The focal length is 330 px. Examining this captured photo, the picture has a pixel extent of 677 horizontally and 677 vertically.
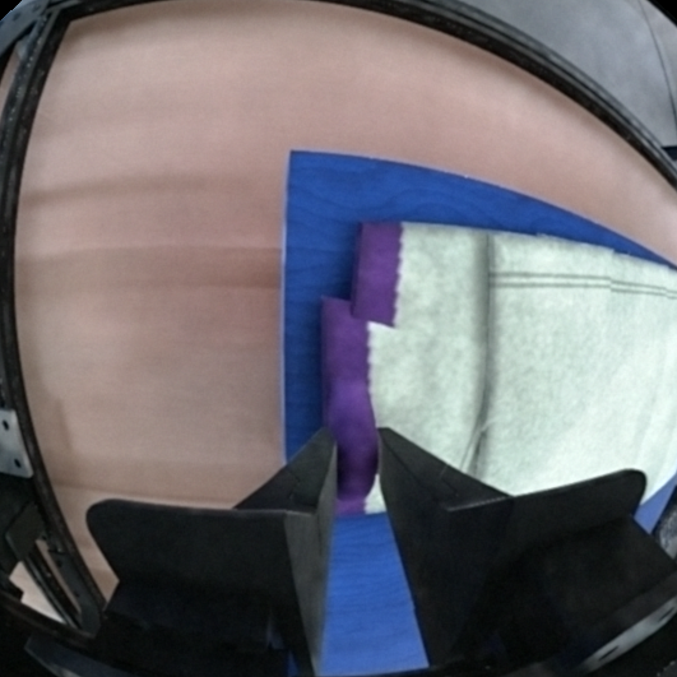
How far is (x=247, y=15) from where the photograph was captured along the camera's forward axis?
13.9 centimetres

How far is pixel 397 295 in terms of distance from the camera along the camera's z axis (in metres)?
0.103

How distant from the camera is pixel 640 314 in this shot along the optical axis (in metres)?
0.132

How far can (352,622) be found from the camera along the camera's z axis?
14.6 centimetres

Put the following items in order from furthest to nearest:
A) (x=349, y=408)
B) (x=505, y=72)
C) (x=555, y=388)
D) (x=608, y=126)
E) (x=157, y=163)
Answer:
(x=608, y=126) > (x=505, y=72) > (x=157, y=163) > (x=555, y=388) > (x=349, y=408)

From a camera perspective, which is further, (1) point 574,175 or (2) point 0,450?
(1) point 574,175

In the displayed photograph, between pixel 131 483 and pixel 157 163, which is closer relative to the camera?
pixel 157 163

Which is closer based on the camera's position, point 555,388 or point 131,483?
point 555,388

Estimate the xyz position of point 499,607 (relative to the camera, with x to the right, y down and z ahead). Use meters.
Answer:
(0.024, 0.040, 0.034)

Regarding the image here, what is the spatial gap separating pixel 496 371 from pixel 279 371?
0.402 feet

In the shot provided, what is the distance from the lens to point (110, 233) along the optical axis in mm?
154

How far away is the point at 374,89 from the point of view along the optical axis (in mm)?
168

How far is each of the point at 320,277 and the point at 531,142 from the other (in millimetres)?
222

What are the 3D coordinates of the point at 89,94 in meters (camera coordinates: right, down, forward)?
(-0.156, -0.159, 0.128)

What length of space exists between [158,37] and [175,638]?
273mm

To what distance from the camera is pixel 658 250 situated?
0.253m

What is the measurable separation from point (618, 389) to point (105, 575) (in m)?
0.422

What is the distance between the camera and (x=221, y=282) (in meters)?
0.175

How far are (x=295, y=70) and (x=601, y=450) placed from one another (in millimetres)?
292

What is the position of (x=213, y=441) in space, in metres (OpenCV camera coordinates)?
(-0.079, 0.064, 0.192)

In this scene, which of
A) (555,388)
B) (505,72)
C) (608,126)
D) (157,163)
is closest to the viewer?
(555,388)

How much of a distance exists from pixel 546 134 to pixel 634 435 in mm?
236

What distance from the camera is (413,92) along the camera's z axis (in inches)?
6.78
